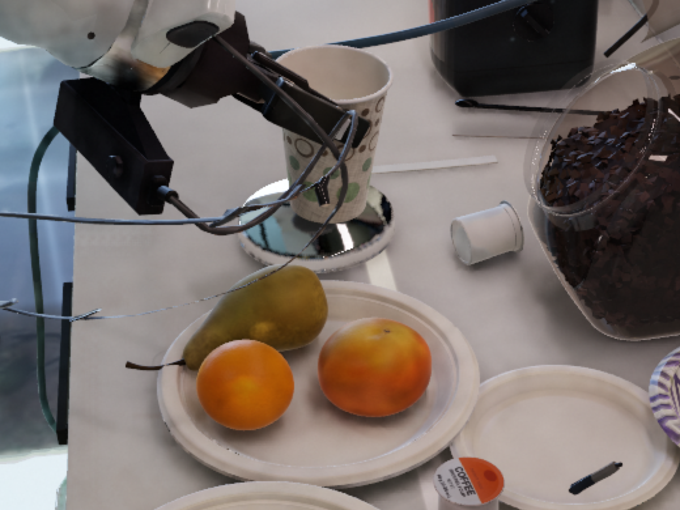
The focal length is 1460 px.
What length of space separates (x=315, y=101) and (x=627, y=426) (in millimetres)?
302

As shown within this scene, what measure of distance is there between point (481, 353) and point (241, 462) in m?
0.21

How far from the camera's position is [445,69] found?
137.2 centimetres

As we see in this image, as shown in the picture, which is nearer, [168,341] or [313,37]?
[168,341]

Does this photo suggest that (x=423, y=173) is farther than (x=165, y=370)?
Yes

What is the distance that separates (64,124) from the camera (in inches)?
39.31

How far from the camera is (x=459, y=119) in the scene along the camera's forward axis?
1.35m

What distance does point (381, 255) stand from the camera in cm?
116.6

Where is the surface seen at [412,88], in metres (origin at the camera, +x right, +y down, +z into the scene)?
(0.070, -0.161, 1.403)

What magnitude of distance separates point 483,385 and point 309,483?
15.4cm

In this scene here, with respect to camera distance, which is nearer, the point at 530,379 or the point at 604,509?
the point at 604,509

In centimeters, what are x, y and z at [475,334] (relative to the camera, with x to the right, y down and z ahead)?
(10.0, 5.8, 107.6)

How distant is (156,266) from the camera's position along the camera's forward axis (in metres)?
1.16

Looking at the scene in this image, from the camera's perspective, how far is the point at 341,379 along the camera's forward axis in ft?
3.20

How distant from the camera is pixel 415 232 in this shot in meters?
1.19

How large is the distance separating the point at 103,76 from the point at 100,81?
0.184 feet

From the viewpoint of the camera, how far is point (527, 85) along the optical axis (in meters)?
1.37
